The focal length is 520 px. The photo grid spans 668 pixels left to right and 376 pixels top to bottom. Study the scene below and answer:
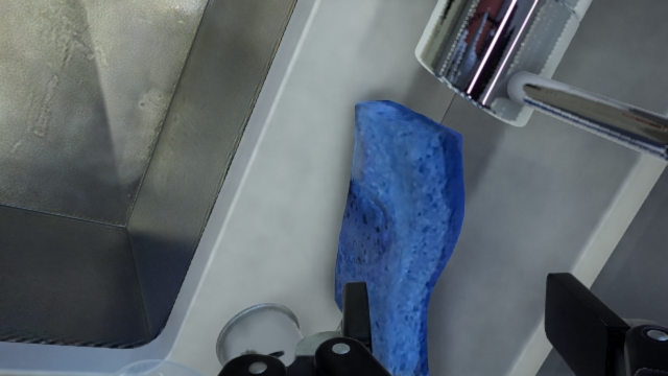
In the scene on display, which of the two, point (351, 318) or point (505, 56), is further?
point (505, 56)

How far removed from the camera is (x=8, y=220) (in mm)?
336

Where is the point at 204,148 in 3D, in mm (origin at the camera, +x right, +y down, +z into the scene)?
(-72, -22, 289)

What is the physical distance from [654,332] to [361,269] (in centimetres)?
14.2

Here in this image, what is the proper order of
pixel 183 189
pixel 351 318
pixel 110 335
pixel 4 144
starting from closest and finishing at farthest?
pixel 351 318
pixel 110 335
pixel 183 189
pixel 4 144

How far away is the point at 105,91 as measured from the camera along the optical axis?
1.160 feet

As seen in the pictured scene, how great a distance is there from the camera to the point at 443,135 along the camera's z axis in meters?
0.192

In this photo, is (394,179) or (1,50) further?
(1,50)

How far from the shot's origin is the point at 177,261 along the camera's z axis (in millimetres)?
280

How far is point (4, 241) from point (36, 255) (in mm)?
20

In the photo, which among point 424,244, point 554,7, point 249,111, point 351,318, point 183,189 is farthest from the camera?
point 183,189

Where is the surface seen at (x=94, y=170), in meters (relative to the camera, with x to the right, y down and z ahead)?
(-0.169, -0.012, 0.370)

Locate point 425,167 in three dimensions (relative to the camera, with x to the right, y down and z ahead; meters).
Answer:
(0.033, -0.007, 0.192)

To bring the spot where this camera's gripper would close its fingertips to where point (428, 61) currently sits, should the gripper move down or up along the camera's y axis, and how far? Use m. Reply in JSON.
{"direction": "up", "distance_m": 0.079}

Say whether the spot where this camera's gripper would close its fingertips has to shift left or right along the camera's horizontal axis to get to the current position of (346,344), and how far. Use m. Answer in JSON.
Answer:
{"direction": "left", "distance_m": 0.035}

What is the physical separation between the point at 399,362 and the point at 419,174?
0.087m

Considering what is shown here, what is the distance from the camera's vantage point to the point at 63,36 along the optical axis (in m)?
0.331

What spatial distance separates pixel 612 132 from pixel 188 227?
0.695 ft

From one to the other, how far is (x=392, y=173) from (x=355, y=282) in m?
0.065

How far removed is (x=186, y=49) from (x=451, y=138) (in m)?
0.236

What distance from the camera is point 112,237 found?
0.372 meters

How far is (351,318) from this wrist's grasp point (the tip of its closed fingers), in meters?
0.046

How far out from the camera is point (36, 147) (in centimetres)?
34.8

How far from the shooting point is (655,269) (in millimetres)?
183

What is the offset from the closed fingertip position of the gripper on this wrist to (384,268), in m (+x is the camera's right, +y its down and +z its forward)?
(-0.017, -0.002, 0.055)

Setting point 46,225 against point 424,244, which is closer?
point 424,244

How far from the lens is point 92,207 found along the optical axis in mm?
378
